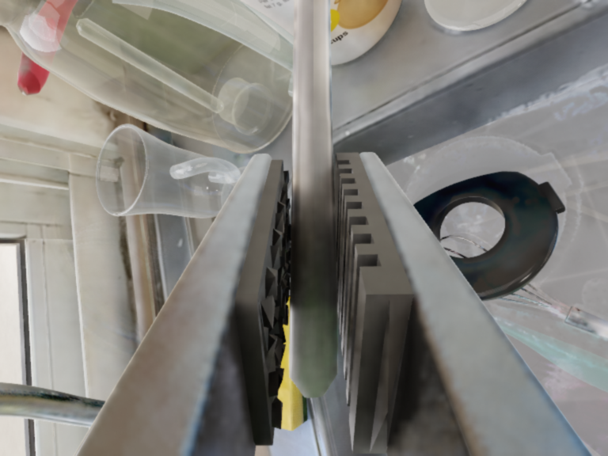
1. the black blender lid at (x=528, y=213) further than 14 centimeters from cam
Yep.
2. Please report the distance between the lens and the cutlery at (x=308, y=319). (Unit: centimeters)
Roughly 6.3 centimeters.
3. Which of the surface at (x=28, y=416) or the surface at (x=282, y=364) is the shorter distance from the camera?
The surface at (x=28, y=416).
